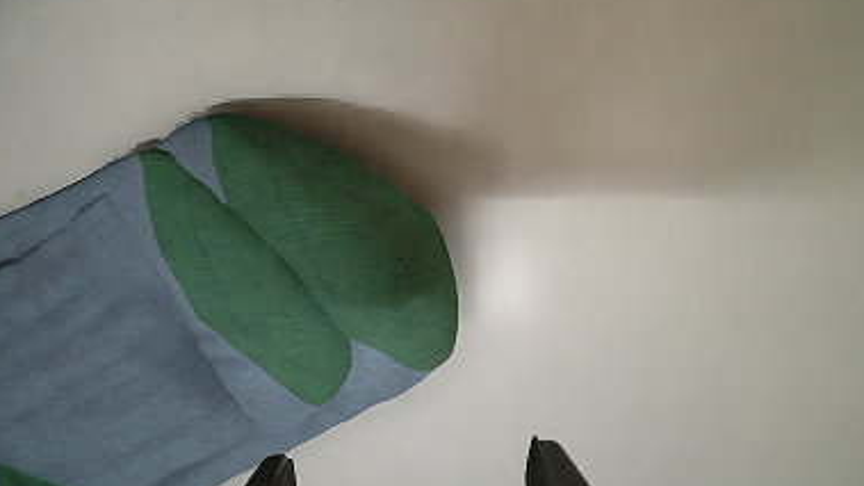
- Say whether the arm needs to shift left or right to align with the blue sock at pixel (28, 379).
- left
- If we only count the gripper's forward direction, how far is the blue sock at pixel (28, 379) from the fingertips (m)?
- 0.057 m
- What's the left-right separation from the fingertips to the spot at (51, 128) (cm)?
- left: 9.0 cm
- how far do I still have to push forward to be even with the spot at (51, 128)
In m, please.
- 0.077 m
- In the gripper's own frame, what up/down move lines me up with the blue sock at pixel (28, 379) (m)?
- down: 0.029 m
